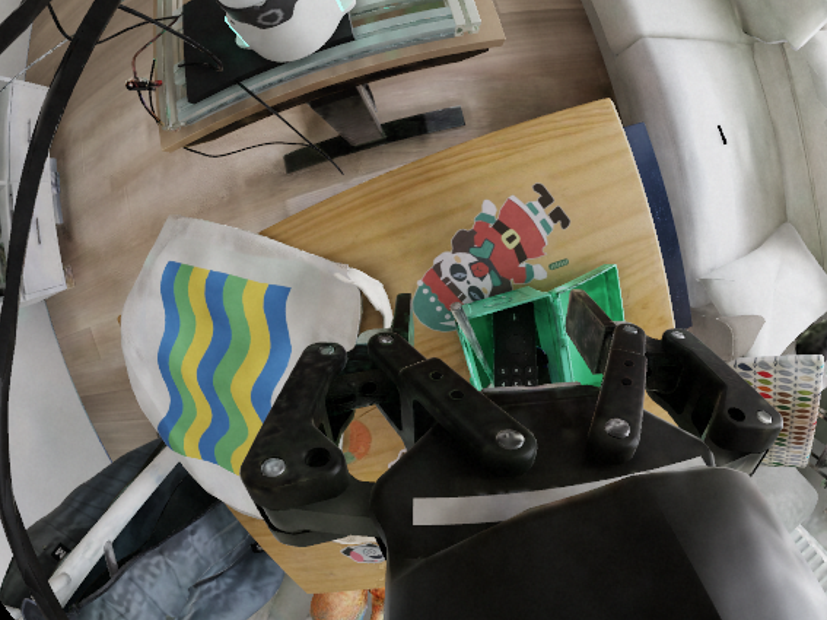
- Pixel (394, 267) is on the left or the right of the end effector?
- Left.
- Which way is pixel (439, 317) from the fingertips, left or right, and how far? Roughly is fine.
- Left: 2 cm.
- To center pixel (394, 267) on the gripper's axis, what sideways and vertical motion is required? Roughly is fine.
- Left: 6 cm; down: 4 cm.
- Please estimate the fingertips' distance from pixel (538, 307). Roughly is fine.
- 15 cm.
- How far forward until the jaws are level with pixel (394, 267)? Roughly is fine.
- 15 cm.
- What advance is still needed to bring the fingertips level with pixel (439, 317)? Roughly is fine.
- 14 cm.
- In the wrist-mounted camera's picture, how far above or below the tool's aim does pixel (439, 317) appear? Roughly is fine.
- Down: 8 cm.
